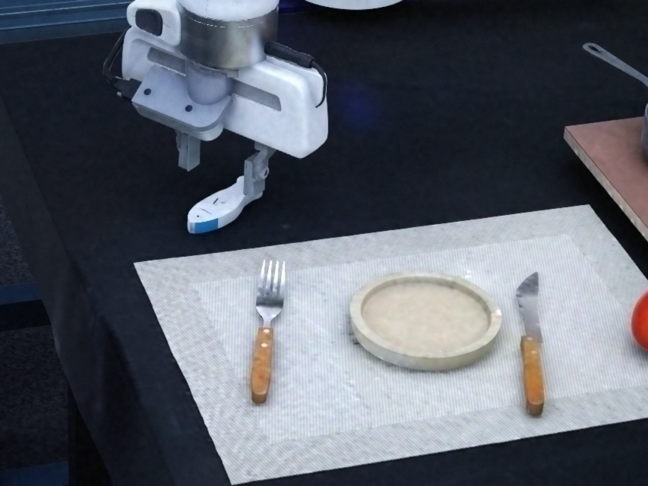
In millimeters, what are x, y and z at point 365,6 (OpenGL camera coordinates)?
(44, 249, -2357)

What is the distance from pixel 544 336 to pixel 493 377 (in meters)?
0.08

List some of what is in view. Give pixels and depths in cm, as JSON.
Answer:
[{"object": "knife", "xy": [535, 387], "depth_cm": 181.5}, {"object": "fork", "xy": [262, 307], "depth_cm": 190.8}, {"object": "beige round plate", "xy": [451, 309], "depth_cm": 191.0}]

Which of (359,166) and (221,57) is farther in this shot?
(359,166)

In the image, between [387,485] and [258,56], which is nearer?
[387,485]

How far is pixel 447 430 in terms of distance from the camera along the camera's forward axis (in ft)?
5.86

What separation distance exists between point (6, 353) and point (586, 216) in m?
1.36

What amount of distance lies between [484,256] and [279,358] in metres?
0.25

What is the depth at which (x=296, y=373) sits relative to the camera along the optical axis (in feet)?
6.03

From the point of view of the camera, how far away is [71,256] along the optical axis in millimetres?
1972

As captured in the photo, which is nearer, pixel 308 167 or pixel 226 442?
pixel 226 442

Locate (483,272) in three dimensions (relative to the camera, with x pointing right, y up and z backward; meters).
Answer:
(0.141, -0.026, -1.979)

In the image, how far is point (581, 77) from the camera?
2294 mm

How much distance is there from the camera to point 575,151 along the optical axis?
2.11 m

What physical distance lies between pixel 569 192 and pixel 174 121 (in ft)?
1.31

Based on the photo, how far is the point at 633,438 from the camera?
5.880ft

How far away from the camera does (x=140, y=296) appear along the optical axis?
6.309 feet

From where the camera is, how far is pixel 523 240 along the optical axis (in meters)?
2.03
